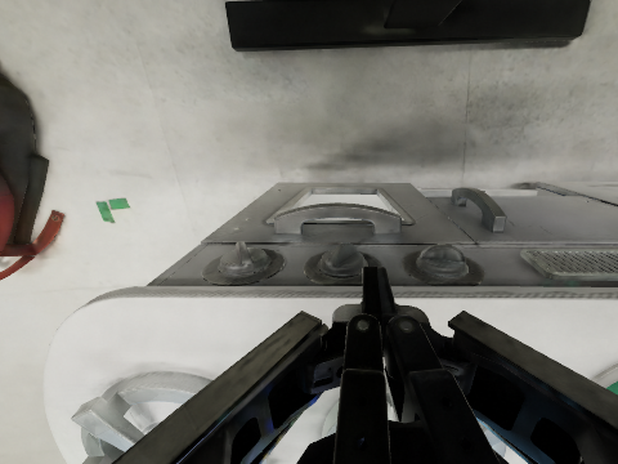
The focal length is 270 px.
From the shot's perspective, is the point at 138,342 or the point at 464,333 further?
the point at 138,342

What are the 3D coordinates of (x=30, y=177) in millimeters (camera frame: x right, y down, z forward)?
(-567, -113, 668)

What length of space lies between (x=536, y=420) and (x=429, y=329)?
37mm

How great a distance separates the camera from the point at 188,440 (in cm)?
6.3

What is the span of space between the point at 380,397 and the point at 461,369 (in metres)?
0.035

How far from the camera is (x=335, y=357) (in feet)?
0.294

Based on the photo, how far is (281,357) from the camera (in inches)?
3.12

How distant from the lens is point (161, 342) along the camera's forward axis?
0.191m

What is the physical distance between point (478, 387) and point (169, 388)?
182mm

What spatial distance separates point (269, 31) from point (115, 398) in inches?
20.90

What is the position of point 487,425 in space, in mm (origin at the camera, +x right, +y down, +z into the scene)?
(60, 65, 82)

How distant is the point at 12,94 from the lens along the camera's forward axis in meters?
0.594

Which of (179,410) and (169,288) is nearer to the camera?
(179,410)

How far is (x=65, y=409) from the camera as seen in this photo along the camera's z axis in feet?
0.743

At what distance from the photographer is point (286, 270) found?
0.684ft

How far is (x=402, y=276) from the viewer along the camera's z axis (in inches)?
7.35

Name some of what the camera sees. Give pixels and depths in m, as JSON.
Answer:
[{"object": "stove knob", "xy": [238, 261], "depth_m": 0.208}]

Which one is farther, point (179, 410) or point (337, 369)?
point (337, 369)
